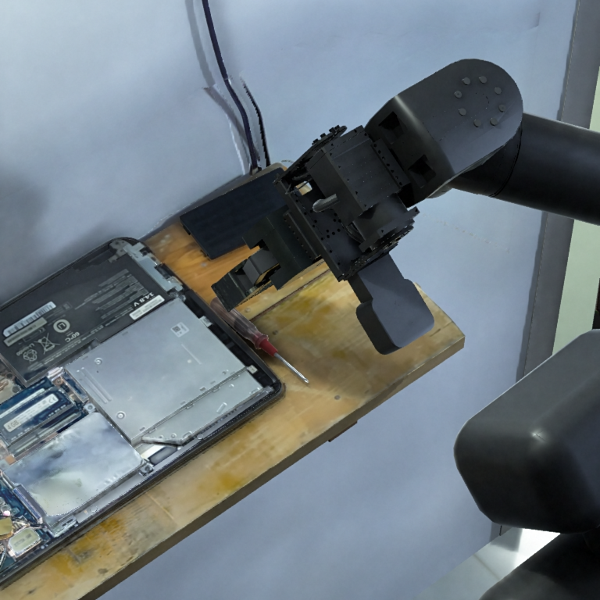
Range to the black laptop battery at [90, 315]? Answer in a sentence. In camera coordinates, the black laptop battery at [90, 315] has a depth of 1.79m.
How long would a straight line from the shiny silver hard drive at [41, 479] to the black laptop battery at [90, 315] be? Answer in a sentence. In the real scene, the shiny silver hard drive at [41, 479] and the black laptop battery at [90, 315] are separated by 0.18m, point to point.
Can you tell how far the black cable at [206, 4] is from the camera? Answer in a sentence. Along the camera's viewing axis, the black cable at [206, 4] is 1.71m out.
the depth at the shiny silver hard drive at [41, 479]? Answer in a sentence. The depth of the shiny silver hard drive at [41, 479] is 1.69m.
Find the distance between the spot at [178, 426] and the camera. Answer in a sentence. The z-distance from the camera to the spot at [178, 426] is 1.72m.
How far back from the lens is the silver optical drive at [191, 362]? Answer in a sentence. The scene depth at the silver optical drive at [191, 362] is 1.76m.
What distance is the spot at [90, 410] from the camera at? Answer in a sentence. The scene depth at the spot at [90, 410] is 1.73m.
